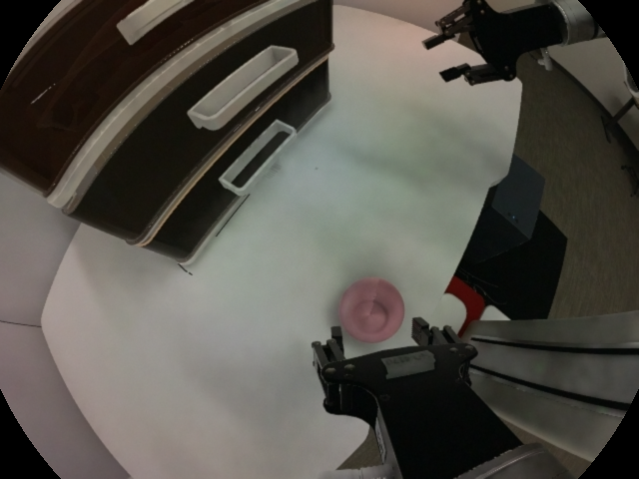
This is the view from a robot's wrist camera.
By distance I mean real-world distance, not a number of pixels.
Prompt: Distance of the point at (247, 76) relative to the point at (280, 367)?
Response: 0.293 meters

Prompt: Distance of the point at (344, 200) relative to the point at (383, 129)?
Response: 0.137 meters

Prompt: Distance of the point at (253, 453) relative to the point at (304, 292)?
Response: 0.221 meters

